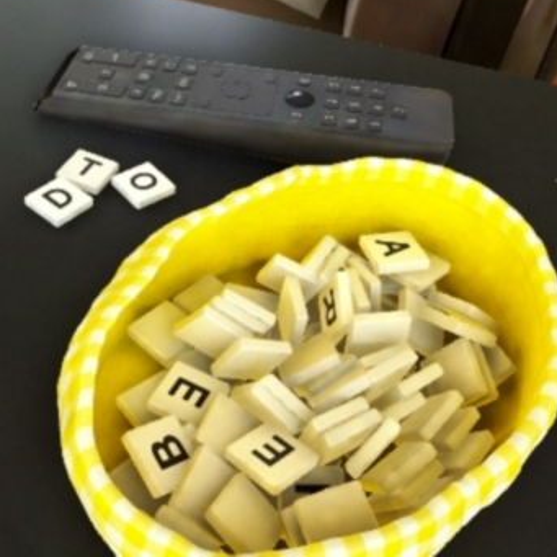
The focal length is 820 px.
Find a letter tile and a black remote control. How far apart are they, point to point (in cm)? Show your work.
Letter tile: at (348, 391), depth ~ 23.4 cm
Black remote control: at (358, 126), depth ~ 33.5 cm
Gap across the image ~ 8.8 cm
Depth gap = 33.5 - 23.4 = 10.1 cm
Total distance = sqrt(gap across the image**2 + depth gap**2) = sqrt(8.8**2 + 10.1**2) = 13.4 cm
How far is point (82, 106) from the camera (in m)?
0.349
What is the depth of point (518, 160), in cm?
37.6
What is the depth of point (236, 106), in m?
0.345
